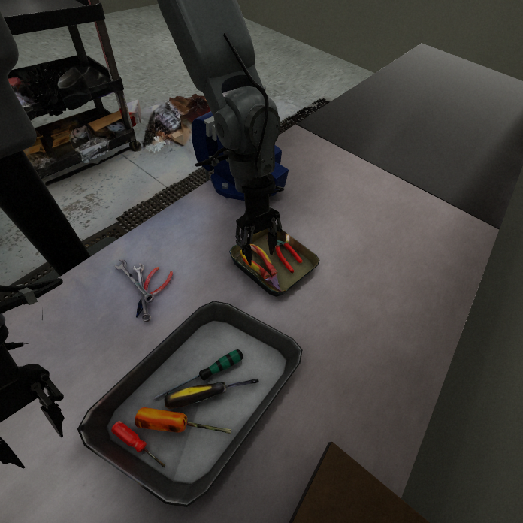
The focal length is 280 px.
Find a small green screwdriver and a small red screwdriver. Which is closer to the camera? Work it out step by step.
Small green screwdriver: pixel (228, 363), depth ≈ 56.6 cm
Small red screwdriver: pixel (131, 441), depth ≈ 48.2 cm
Depths: 48.2 < 56.6
Answer: small red screwdriver
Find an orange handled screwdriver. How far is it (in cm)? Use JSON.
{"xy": [150, 415], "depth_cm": 48.9}
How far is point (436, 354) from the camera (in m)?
0.665
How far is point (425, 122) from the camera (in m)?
1.293
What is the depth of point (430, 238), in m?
0.877
